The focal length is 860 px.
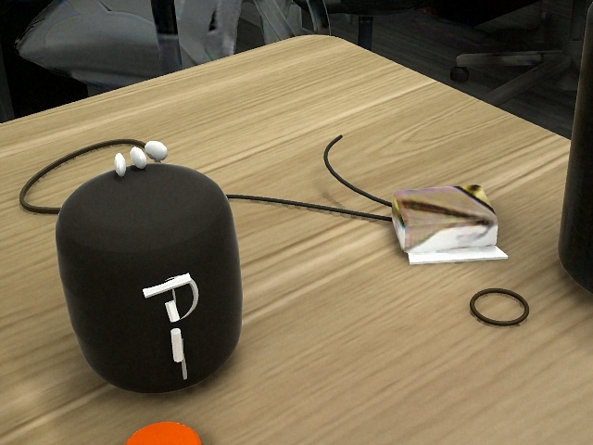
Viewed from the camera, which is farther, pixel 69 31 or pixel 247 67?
pixel 69 31

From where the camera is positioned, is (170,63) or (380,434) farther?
(170,63)

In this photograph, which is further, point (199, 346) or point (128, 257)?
point (199, 346)

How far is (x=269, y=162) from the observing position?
2.168 ft

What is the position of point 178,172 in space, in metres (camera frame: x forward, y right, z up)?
(0.445, -0.061, 0.026)

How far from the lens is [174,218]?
0.408m

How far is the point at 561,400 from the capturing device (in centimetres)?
43.8

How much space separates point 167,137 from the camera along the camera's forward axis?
0.703 metres

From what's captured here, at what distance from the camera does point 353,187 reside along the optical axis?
1.934 feet

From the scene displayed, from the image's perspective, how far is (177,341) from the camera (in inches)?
16.40

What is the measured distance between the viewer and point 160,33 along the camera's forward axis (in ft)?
4.127

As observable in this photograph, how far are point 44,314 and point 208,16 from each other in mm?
1190

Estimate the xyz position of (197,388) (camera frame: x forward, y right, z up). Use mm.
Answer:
(455, -52, -88)

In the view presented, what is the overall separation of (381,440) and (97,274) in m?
0.159

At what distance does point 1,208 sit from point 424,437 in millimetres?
358

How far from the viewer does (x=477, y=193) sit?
1.854 ft

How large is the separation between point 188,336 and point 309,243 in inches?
6.36
